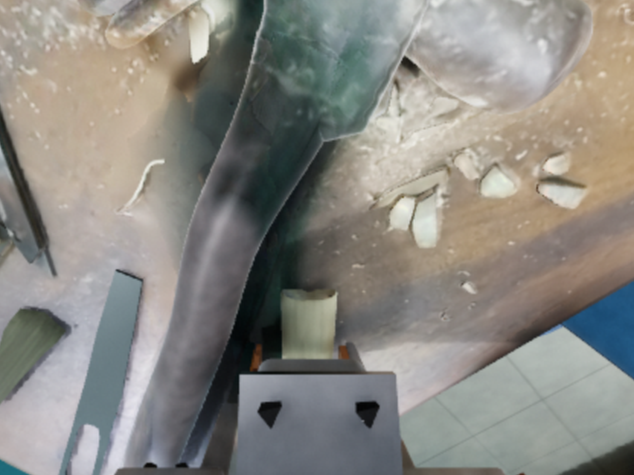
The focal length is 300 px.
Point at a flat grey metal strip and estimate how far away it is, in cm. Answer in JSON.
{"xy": [119, 306], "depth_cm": 14.0}
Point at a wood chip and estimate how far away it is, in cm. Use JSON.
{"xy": [573, 195], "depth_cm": 12.1}
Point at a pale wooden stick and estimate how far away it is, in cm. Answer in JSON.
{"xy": [317, 315], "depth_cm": 13.3}
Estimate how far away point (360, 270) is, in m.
0.14
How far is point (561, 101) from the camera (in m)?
0.11
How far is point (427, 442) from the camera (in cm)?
121.7
